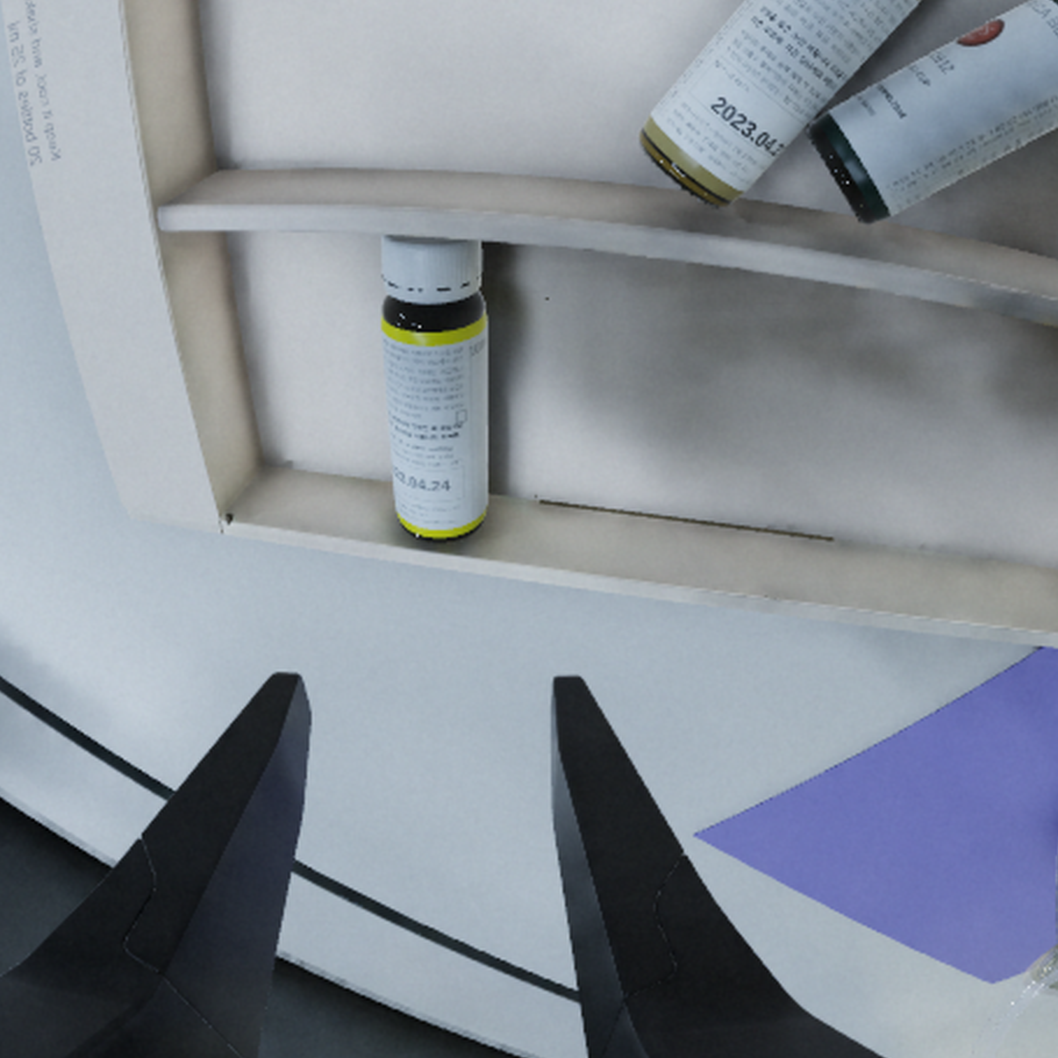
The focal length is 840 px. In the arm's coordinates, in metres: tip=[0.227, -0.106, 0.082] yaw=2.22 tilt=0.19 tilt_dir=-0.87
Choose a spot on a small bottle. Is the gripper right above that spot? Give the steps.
Small bottle: at (440, 345)
Where the gripper would land: (543, 358)
Error right in the image ≈ -0.018 m
Error up in the image ≈ 0.014 m
Image right, in the arm's axes = (cos(yaw), sin(yaw)) = (cos(2.22), sin(2.22)) = (-0.605, 0.797)
Image up, in the arm's axes = (-sin(yaw), cos(yaw)) = (-0.797, -0.605)
Move = error right * image right + error up * image up = -0.018 * (-0.605, 0.797) + 0.014 * (-0.797, -0.605) = (0.000, -0.023) m
Target = tip + move = (0.227, -0.106) + (0.000, -0.023) = (0.227, -0.129) m
Length of the move = sqrt(0.000^2 + (-0.023)^2) = 0.023 m
Lined up (within 0.02 m)? 0.023 >= 0.02, so no
